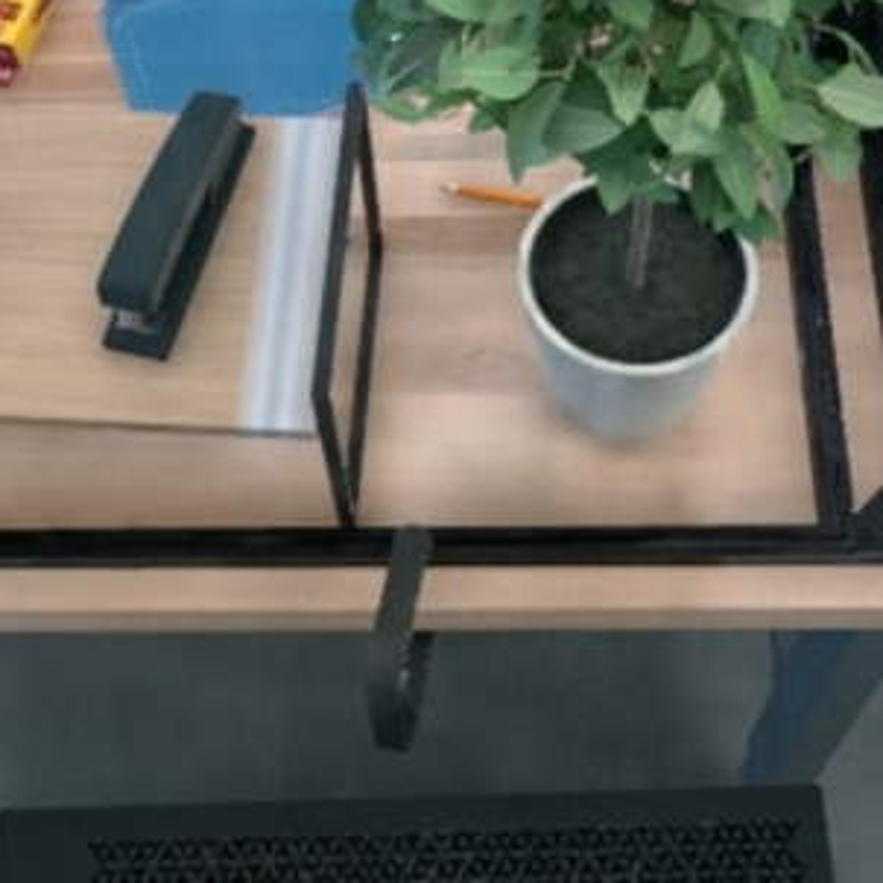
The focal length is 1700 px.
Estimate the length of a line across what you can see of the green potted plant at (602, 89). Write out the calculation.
Actual span ~ 21.1 cm
Opposite edges: (385, 116), (867, 58)
Span in pixels = sqrt((867 - 385)**2 + (116 - 58)**2) = 485 px
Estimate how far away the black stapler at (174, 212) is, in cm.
95.7
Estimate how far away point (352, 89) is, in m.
0.951
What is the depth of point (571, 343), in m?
0.923
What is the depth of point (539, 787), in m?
1.761
